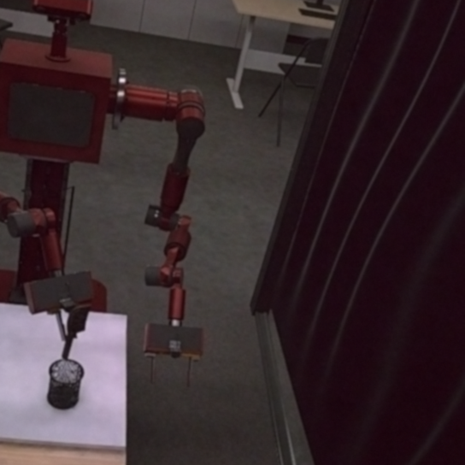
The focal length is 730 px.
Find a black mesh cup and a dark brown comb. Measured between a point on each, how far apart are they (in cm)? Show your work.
Black mesh cup: at (60, 397), depth ≈ 191.5 cm
Dark brown comb: at (77, 314), depth ≈ 172.5 cm
Gap in the image plane ≈ 25.4 cm
Depth gap = 191.5 - 172.5 = 19.0 cm
Total distance = √(gap in the image plane² + depth gap²) = √(25.4² + 19.0²) = 31.7 cm
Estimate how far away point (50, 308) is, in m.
1.76
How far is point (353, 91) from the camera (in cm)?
270.4
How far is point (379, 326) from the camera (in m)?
2.29
